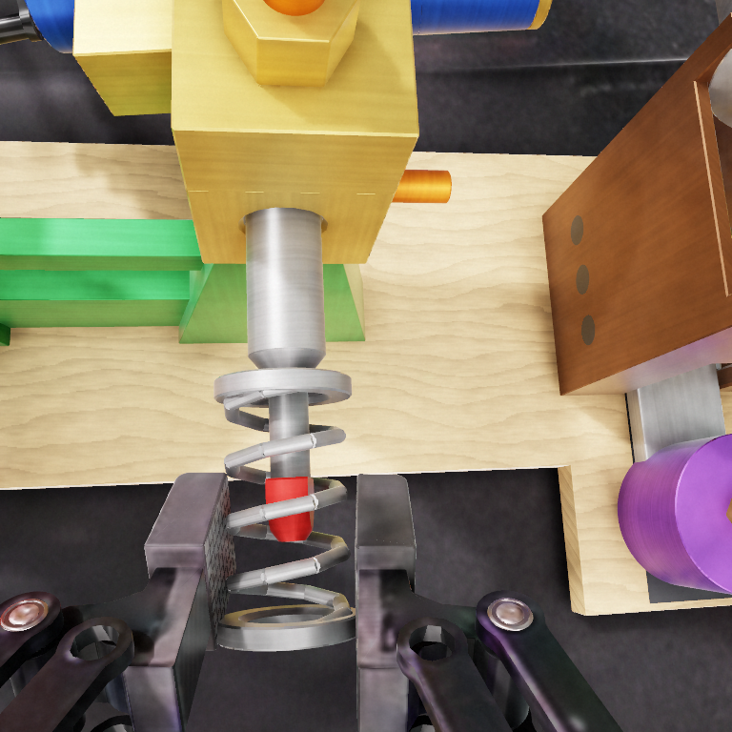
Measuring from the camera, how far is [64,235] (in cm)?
14.3

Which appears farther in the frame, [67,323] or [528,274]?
[528,274]

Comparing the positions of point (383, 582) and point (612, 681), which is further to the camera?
point (612, 681)

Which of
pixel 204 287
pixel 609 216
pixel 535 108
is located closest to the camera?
pixel 204 287

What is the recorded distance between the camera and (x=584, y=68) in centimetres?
24.6

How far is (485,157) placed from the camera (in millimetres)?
222

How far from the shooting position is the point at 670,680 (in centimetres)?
21.0

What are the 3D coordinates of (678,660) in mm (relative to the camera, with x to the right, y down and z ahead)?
(91, 86, 212)

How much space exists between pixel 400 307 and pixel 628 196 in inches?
2.70

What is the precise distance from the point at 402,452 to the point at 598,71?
150mm

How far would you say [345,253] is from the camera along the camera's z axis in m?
0.13

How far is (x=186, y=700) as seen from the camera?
85 millimetres

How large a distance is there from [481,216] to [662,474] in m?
0.09

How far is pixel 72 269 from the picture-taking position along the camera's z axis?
15.0 cm

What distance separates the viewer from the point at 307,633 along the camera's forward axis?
0.10 metres

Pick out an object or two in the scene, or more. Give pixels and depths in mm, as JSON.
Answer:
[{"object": "spring", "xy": [307, 618], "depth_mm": 111}]

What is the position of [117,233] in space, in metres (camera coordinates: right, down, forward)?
(-0.050, -0.026, 0.145)

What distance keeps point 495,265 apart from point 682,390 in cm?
6.5
